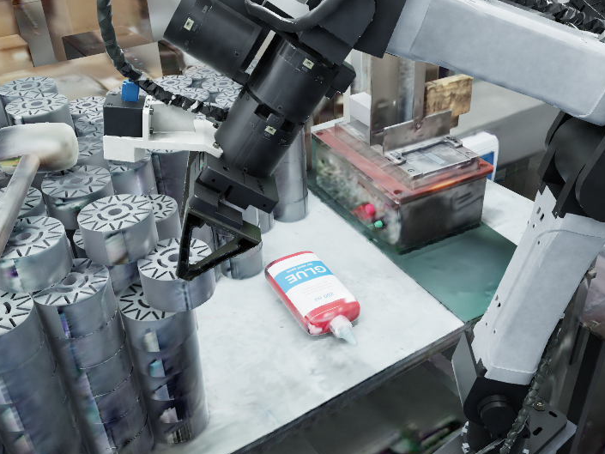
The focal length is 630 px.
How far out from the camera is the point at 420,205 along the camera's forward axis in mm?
1012

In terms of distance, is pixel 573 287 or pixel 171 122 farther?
pixel 573 287

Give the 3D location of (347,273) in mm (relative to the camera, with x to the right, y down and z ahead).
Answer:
(73, 75, 1018)

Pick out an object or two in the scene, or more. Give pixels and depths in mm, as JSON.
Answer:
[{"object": "wooden block", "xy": [441, 94], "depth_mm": 1033}, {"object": "rotor core", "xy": [130, 215], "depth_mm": 633}, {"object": "red glue bottle", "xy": [289, 275], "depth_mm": 948}]

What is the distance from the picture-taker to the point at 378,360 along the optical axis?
2.806 feet

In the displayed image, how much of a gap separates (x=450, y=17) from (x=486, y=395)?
37.5 cm

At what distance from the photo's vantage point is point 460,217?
107.5 centimetres

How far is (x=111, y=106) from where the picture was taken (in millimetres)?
468

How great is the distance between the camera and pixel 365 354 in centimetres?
86.4

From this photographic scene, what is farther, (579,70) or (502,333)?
(502,333)

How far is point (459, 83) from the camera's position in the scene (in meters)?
1.041

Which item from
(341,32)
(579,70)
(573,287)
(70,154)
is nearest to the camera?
(341,32)

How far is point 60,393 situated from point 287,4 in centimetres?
44.0

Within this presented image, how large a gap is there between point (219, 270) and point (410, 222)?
12.69 inches

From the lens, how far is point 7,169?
69.6 centimetres

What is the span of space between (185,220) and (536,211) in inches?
12.15

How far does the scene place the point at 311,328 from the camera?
0.875 metres

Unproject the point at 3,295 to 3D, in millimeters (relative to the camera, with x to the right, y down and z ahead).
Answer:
(-283, 65, 596)
